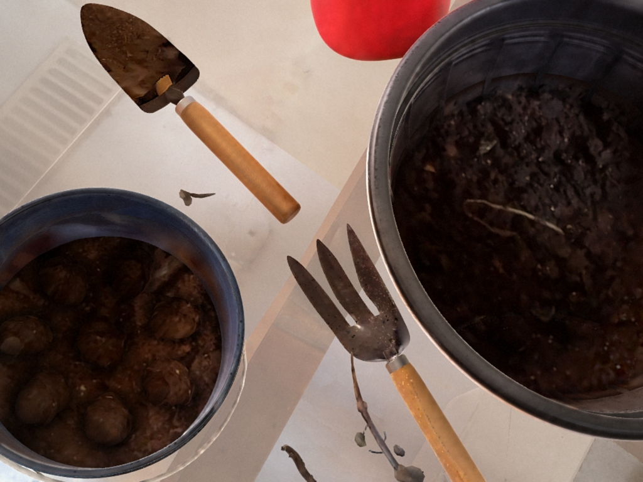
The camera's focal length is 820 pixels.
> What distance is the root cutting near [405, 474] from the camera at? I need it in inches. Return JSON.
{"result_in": 23.4}
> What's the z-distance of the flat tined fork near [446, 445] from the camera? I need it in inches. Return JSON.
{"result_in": 23.4}
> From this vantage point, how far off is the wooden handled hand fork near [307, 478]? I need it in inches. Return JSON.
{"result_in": 22.2}
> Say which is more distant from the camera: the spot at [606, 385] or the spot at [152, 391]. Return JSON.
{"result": "spot at [606, 385]"}
